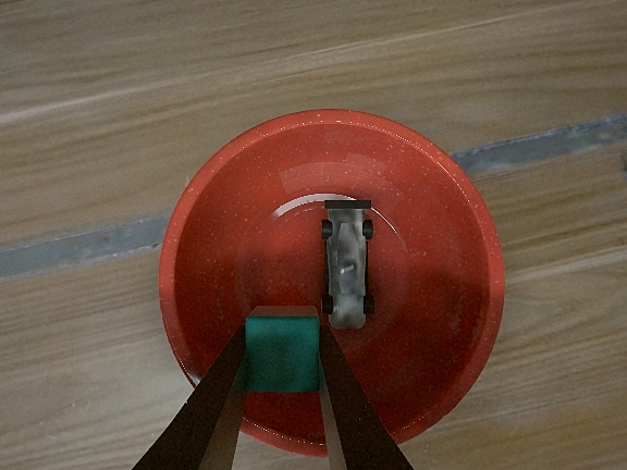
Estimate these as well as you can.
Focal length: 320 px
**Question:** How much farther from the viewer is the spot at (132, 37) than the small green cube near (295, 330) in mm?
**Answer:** 106 mm

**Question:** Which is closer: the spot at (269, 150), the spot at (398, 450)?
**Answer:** the spot at (398, 450)

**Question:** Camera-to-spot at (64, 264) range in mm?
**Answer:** 201 mm

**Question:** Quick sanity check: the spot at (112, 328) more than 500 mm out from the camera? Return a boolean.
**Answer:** false

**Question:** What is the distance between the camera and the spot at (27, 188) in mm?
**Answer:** 204 mm

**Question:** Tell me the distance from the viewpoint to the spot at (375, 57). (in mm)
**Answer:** 219 mm

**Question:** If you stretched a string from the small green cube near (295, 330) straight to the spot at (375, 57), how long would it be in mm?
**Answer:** 195 mm

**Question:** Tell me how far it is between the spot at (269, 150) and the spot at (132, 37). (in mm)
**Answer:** 143 mm

